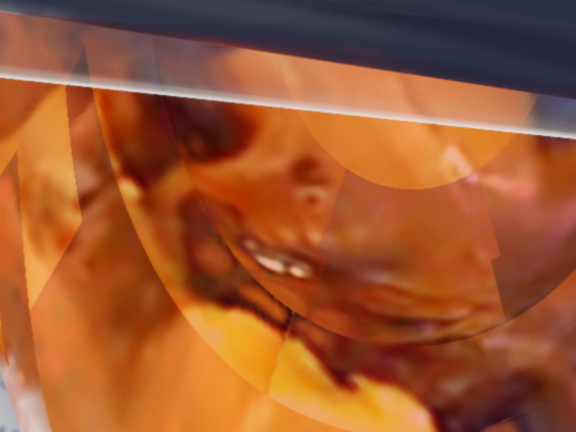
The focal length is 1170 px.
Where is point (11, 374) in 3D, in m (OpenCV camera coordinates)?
(-0.019, 0.011, 0.082)

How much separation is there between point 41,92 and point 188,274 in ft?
0.057

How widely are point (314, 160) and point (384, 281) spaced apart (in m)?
0.011

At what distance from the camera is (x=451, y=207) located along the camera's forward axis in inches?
3.04

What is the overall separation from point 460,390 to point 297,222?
0.021m

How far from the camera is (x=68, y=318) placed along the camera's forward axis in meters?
0.080

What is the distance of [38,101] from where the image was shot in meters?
0.084

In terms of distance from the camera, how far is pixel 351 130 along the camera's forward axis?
76 mm

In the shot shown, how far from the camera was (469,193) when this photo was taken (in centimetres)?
7.7

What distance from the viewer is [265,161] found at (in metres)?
0.079

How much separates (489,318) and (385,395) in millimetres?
10

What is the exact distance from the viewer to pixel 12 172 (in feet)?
0.274

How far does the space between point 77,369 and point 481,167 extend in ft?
0.098

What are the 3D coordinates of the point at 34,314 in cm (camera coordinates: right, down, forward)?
(-1.7, 0.7, 7.9)

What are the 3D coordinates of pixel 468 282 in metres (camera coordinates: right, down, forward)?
(0.013, 0.005, 0.082)

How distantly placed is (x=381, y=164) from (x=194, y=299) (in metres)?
0.022

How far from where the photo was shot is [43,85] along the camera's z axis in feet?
0.276

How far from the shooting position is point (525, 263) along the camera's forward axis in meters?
0.083
